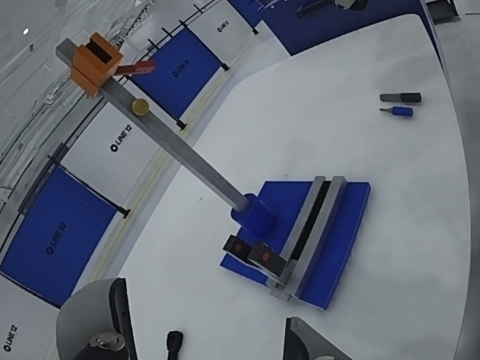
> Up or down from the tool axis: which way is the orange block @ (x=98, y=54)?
Up.
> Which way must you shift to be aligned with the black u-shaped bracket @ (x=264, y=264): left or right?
Right.
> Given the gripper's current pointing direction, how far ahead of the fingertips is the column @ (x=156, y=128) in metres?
0.110 metres.
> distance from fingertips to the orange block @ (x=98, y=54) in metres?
0.190 metres.
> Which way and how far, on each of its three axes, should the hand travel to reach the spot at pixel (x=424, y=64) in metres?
0.295 metres to the right, 0.245 metres up and 0.166 metres forward.
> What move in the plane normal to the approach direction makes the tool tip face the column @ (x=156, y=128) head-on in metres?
0.056 metres to the left and 0.112 metres up.
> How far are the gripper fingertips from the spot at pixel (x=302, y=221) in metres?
0.168 metres.
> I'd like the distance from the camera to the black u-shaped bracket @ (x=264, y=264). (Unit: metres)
0.174 metres.
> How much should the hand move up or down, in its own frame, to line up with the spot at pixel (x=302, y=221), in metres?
0.027 metres up.
